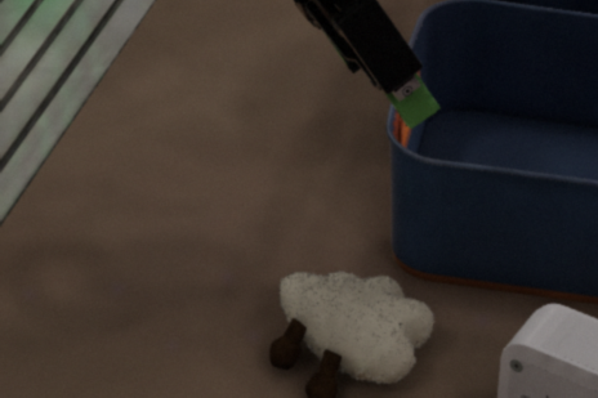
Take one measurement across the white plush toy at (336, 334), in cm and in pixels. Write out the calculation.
True size ≈ 8.8 cm
Opposite edges: (283, 334), (430, 334)
Size in pixels = 430 - 283 = 147 px
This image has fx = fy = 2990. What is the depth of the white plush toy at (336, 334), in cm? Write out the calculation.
Distance = focal length * true size / size in pixels = 2990 * 8.8 / 147 = 179.0 cm
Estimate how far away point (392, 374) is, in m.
1.775
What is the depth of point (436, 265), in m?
1.877
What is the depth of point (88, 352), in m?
1.800
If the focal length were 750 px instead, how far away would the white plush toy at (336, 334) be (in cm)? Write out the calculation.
Distance = focal length * true size / size in pixels = 750 * 8.8 / 147 = 44.9 cm
